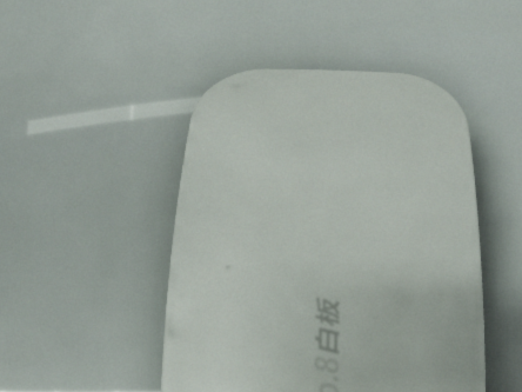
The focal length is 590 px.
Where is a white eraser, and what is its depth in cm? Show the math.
Position in the image: (302, 188)
Edge pixels: (161, 377), (485, 377)
Size in the image = 485 − 161 = 324 px
Real size ≈ 5.9 cm
Distance from the camera = focal length × real size ÷ size in the image = 590 × 5.9 ÷ 324 = 10.7 cm
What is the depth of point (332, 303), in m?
0.105
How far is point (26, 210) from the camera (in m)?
0.142
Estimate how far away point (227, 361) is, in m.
0.102
